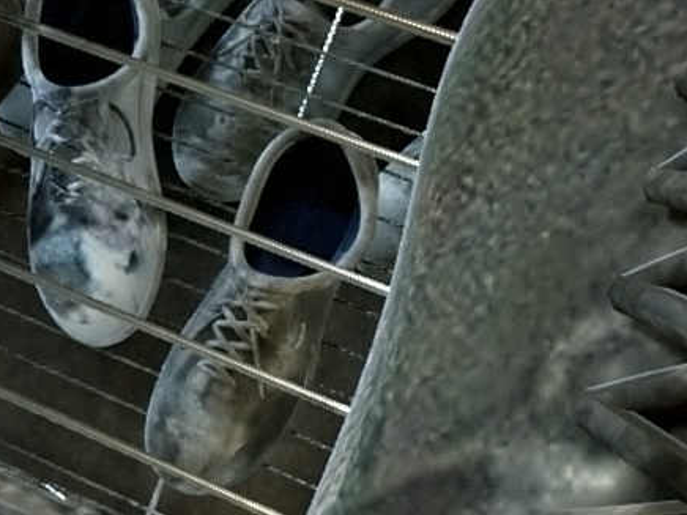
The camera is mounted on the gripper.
Identify the one closer to the camera: the spot at pixel (x=525, y=378) or the spot at pixel (x=126, y=345).
The spot at pixel (x=525, y=378)
Can you tell how far the spot at pixel (x=221, y=416) is from the camera?
24.3 inches
Determine whether the spot at pixel (x=497, y=22) is located at a distance greater than 10 inches from the camera.
No
Checking: how far is the spot at pixel (x=661, y=484) from my camera right now?
3.5 inches
What's the distance between the spot at pixel (x=525, y=378) and the spot at pixel (x=497, y=22)?
2.3 inches
From this vantage point, how far off is the spot at pixel (x=3, y=186)?
35.4 inches
